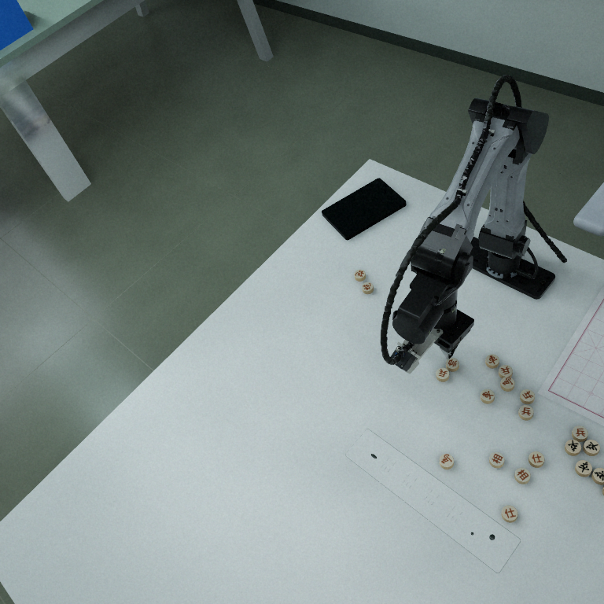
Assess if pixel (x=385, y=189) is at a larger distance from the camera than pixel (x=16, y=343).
No
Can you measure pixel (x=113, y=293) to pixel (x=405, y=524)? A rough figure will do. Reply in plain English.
They're about 1.8 meters apart.
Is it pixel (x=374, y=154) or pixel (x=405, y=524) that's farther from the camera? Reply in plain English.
Pixel (x=374, y=154) is the more distant one.
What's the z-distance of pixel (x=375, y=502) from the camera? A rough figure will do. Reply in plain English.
The camera is 1.0 meters from pixel (x=375, y=502).
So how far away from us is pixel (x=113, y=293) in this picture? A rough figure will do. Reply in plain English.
Somewhere near 2.5 meters.
